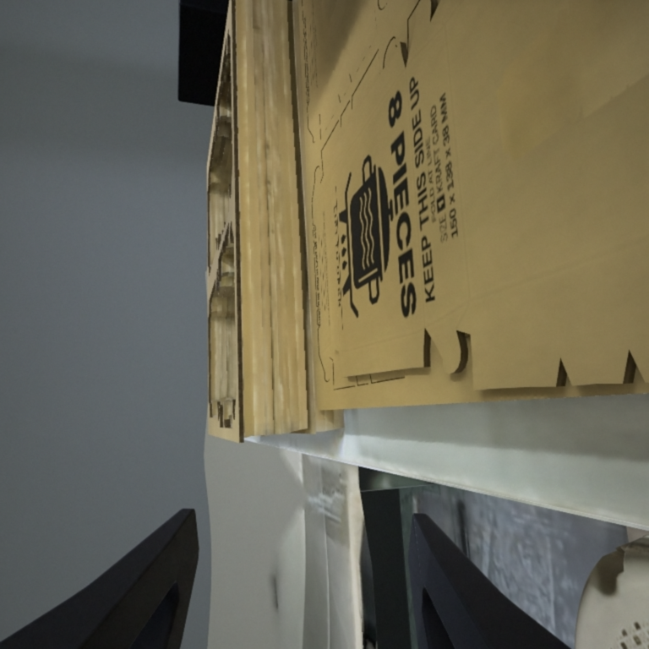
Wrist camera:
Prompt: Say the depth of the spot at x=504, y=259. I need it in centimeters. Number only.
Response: 19.8

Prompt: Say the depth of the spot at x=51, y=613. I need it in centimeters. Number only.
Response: 6.6

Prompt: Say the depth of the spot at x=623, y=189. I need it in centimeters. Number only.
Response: 14.6

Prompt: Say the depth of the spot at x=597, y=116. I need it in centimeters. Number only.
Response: 15.5

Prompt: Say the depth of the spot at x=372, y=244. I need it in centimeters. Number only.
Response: 33.0

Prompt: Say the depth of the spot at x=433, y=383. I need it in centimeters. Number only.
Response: 25.9

